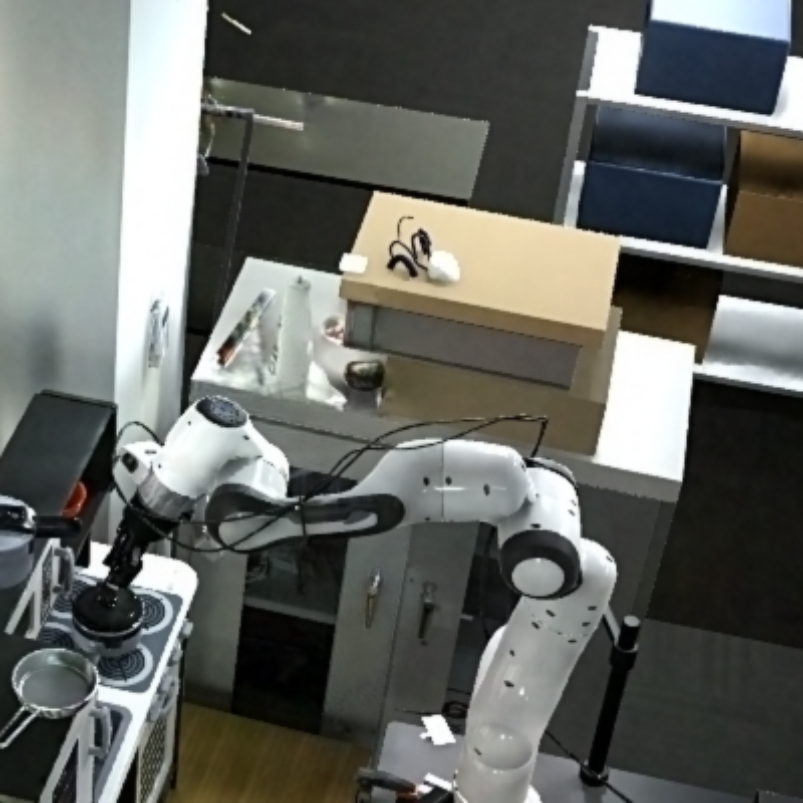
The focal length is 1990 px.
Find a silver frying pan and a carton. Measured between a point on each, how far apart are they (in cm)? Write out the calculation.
Silver frying pan: at (59, 691), depth ≈ 281.7 cm
Carton: at (539, 261), depth ≈ 362.4 cm
Offset across the image ≈ 105.0 cm
Depth offset = 362.4 − 281.7 = 80.7 cm
Straight-line distance = √(offset across the image² + depth offset²) = √(105.0² + 80.7²) = 132.4 cm
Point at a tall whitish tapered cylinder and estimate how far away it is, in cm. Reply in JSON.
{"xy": [298, 310], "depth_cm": 365.5}
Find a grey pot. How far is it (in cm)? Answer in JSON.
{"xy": [21, 567], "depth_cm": 297.1}
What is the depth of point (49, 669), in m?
2.849
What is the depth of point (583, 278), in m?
3.591
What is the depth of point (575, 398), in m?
3.555
